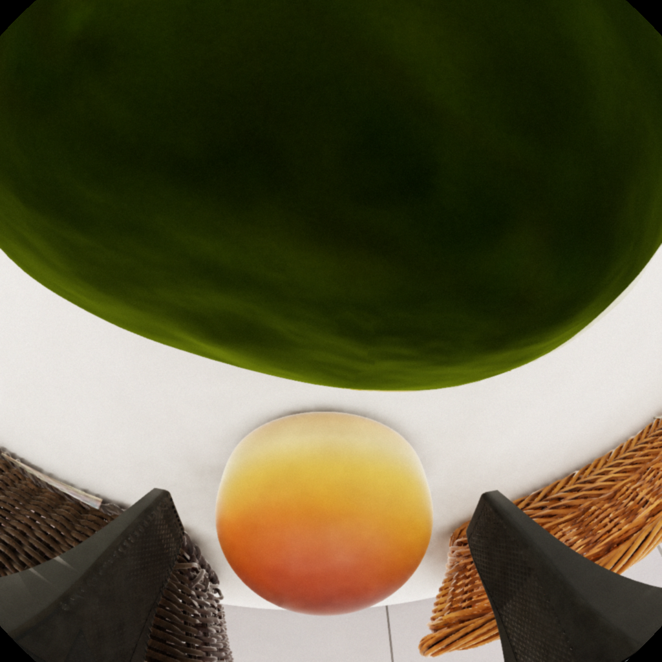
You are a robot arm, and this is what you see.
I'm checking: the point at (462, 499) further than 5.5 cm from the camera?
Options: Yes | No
Yes
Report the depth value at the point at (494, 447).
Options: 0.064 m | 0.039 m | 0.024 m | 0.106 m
0.106 m
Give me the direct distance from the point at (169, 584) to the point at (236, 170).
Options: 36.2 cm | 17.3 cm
17.3 cm
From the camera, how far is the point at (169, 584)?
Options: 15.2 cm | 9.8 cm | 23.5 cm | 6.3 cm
9.8 cm
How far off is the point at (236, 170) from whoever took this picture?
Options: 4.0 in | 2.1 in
2.1 in
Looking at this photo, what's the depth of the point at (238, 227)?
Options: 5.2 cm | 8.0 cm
5.2 cm
